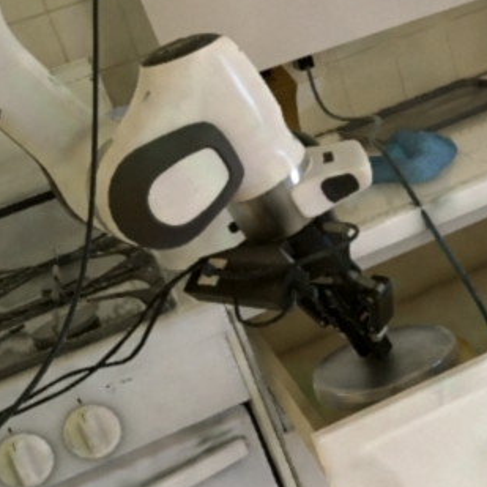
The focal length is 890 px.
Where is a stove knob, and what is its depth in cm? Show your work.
Pixel: (33, 454)
Endpoints: (3, 481), (43, 440)
Apparent span = √((43 − 3)² + (481 − 440)²) = 57 px
True span ≈ 5.7 cm
Depth = focal length × true span / apparent span = 890 × 5.7 / 57 = 89.0 cm
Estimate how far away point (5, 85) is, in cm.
70.2
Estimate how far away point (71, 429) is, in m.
0.927
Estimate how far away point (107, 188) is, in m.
0.674
